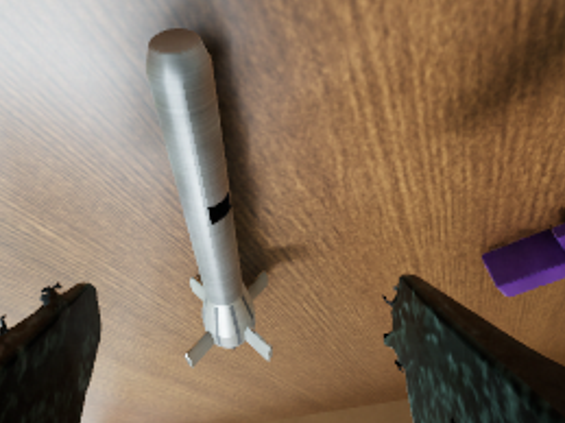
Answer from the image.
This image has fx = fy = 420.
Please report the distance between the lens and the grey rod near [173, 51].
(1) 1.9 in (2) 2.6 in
2
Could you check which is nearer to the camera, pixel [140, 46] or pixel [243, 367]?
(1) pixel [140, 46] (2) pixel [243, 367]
1
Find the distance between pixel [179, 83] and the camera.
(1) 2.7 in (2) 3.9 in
1
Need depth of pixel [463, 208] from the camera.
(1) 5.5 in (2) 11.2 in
1
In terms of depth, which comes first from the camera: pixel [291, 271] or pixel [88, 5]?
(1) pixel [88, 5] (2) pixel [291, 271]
1
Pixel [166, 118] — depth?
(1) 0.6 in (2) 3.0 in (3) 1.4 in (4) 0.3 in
2
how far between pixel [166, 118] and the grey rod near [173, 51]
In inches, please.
0.6 in
